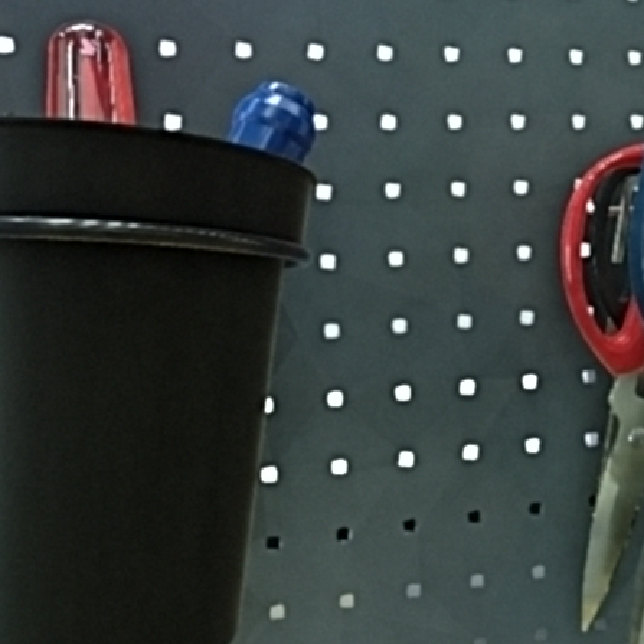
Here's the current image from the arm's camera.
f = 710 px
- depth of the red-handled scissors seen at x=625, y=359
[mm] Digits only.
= 233
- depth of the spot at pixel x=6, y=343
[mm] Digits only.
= 153
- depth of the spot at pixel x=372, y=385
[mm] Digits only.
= 262
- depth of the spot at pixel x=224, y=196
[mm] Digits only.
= 153
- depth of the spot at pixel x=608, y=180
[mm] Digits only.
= 245
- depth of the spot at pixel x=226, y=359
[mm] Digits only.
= 164
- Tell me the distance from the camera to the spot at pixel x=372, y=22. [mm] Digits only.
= 254
